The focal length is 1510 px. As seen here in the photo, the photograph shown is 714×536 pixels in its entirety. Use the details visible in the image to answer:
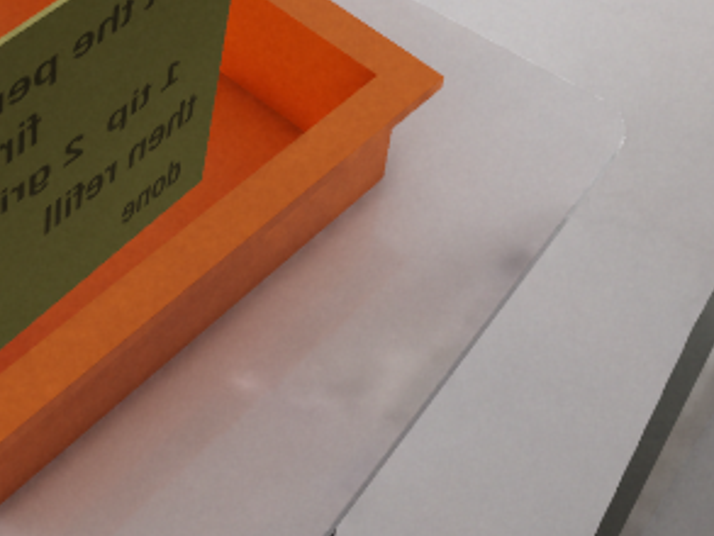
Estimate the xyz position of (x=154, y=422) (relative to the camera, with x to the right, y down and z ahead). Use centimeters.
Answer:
(-8.6, 6.5, 65.1)

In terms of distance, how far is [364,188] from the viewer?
2.402 feet

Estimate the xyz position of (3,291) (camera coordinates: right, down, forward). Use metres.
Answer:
(-0.059, 0.004, 0.257)

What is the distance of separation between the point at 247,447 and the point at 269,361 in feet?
0.14

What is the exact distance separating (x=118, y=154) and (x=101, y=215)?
14mm

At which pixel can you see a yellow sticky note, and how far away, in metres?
[76,103], 0.241 metres

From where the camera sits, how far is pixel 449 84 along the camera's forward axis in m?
0.79

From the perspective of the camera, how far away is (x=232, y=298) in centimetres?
68.4

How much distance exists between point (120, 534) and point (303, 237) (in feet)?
0.54

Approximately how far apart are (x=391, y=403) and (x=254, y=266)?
0.283 feet

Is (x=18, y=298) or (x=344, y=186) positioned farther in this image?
(x=344, y=186)

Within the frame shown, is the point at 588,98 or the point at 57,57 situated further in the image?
the point at 588,98

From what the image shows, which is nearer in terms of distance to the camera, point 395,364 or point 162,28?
point 162,28

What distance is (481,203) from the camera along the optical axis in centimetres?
74.1

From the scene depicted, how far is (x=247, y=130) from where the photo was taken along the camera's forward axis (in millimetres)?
748

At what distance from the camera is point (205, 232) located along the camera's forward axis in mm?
621

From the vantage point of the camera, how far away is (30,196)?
9.66 inches

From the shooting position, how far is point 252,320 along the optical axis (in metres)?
0.69
